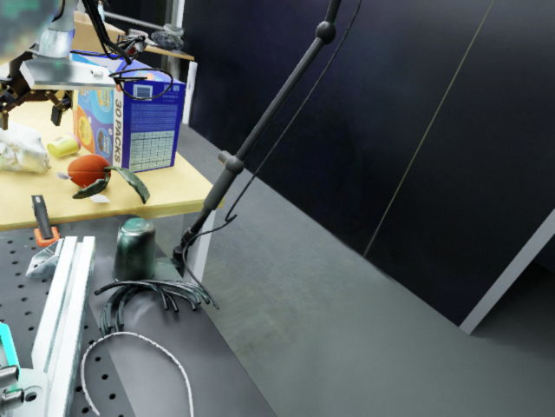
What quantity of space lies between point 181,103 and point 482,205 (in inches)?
61.71

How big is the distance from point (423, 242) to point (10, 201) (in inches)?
74.48

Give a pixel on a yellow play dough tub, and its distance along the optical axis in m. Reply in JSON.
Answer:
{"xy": [66, 148], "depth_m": 0.749}

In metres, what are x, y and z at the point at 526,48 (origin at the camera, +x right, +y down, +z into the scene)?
(1.129, -0.724, 1.391)

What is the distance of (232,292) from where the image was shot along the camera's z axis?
5.034ft

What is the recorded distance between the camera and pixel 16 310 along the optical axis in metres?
0.383

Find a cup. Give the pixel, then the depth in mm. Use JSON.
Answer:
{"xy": [132, 260], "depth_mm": 458}

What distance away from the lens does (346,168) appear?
2.155m

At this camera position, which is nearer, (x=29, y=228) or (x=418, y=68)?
(x=29, y=228)

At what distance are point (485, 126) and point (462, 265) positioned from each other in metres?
0.749

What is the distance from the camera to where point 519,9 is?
1389 millimetres

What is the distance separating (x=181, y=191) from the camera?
2.540 feet

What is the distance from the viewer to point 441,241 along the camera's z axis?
5.827 ft

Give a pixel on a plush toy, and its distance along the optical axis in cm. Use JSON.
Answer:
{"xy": [83, 175], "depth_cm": 62.5}

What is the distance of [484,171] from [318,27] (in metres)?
1.481

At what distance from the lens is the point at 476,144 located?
5.197 ft

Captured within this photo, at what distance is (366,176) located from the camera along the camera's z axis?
2.056 meters

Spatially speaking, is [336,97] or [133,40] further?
[336,97]

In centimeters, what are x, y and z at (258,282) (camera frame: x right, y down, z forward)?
(-10.0, 39.7, 164.5)

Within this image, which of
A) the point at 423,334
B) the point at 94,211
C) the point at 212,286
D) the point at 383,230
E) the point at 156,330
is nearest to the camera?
the point at 156,330
